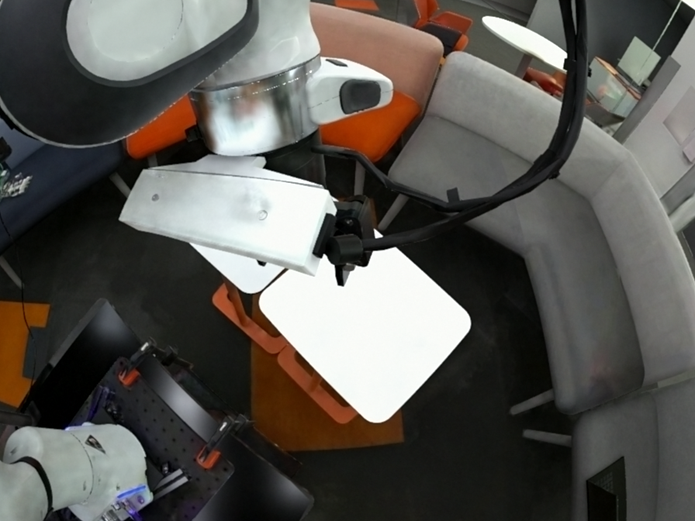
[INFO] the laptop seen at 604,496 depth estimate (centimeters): 52.3
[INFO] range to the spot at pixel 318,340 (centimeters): 67.1
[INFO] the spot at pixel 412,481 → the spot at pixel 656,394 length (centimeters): 117.3
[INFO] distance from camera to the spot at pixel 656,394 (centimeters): 82.0
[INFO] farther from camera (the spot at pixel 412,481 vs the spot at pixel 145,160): spot at pixel 145,160
